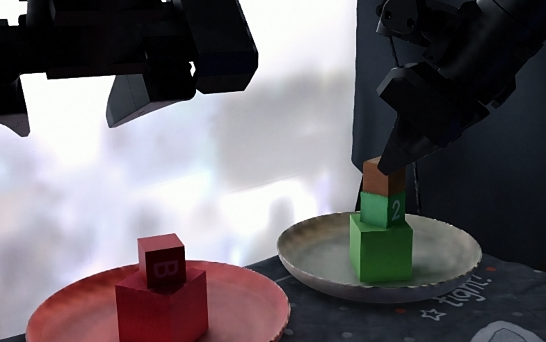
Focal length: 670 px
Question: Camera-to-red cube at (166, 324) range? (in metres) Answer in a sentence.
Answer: Seen from the camera, the red cube at (166, 324) lies at a depth of 0.496 metres.

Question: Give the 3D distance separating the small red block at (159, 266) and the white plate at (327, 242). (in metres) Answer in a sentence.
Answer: The estimated distance from the white plate at (327, 242) to the small red block at (159, 266) is 0.259 metres.

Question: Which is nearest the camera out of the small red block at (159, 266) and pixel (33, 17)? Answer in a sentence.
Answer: Of the two, the small red block at (159, 266) and pixel (33, 17), the one nearest the camera is pixel (33, 17).

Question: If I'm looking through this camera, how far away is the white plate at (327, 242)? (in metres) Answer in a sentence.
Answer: Seen from the camera, the white plate at (327, 242) lies at a depth of 0.716 metres.

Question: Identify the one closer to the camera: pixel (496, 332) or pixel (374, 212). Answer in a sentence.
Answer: Measured from the camera, the closer of pixel (496, 332) and pixel (374, 212) is pixel (496, 332).

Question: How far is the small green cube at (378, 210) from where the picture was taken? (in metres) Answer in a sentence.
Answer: In camera coordinates, the small green cube at (378, 210) has a depth of 0.617 metres.

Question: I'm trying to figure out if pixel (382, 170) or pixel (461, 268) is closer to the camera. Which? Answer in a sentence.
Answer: Of pixel (461, 268) and pixel (382, 170), the one nearer the lens is pixel (382, 170).

